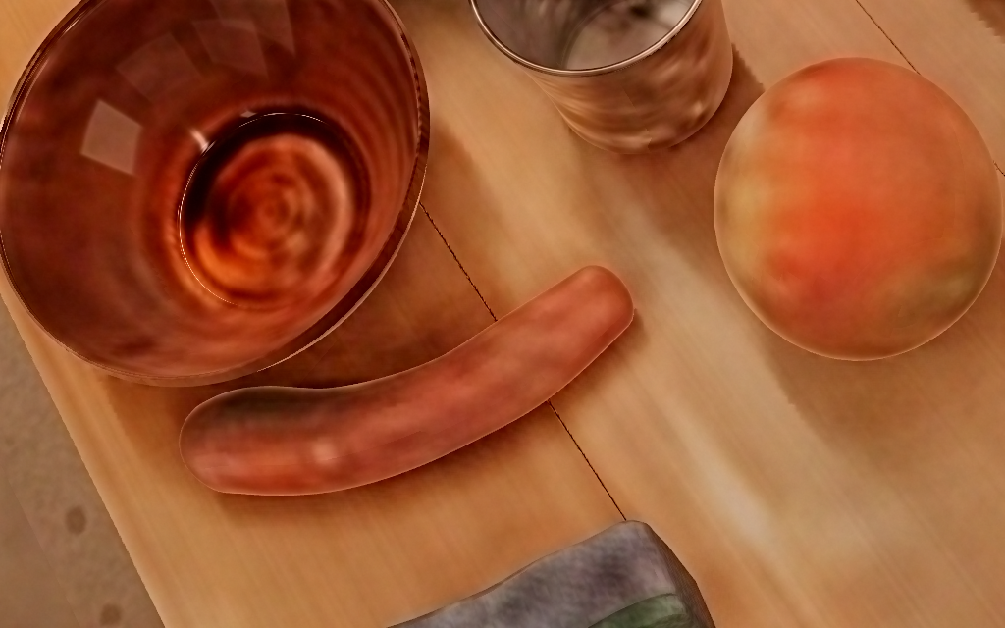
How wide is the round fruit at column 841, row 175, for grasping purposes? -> The breadth of the round fruit at column 841, row 175 is about 81 mm.
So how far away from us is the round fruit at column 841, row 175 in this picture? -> The round fruit at column 841, row 175 has a depth from the camera of 400 mm.
